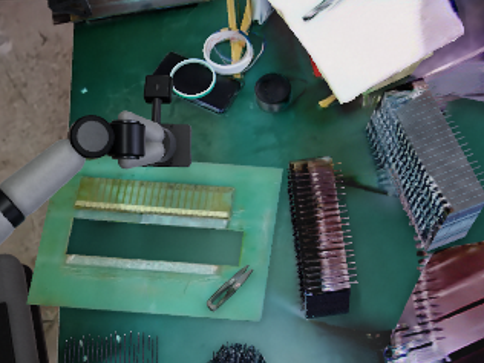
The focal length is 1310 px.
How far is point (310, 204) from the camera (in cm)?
217.2
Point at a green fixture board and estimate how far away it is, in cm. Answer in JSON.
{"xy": [218, 206], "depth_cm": 226.1}
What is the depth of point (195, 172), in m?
2.295
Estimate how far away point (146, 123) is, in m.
1.997
